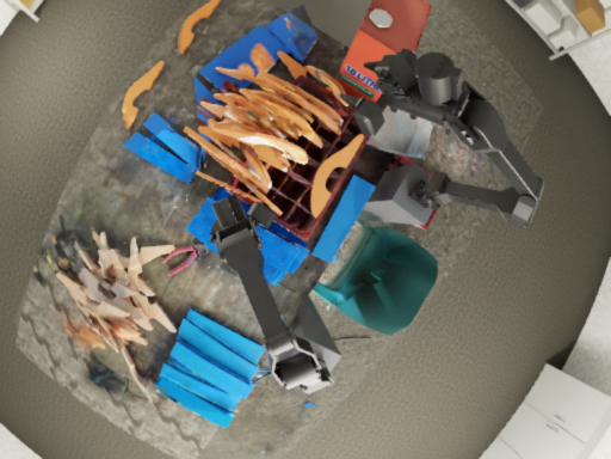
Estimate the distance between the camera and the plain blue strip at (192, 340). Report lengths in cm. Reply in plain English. Its depth is about 91.2 cm.
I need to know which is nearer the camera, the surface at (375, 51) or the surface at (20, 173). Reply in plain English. The closer one is the surface at (375, 51).
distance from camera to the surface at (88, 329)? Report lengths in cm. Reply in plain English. Maybe 88.5 cm.
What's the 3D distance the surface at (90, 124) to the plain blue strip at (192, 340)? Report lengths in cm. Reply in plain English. About 143.5 cm, straight-line.
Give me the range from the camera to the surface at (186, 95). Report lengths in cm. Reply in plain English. Depth: 89.3 cm.
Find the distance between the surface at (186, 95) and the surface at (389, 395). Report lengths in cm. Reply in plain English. approx 202.2 cm
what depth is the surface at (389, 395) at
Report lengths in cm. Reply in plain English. Roughly 176.4 cm from the viewpoint.
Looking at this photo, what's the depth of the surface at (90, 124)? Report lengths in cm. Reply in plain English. The surface at (90, 124) sits about 141.5 cm away.
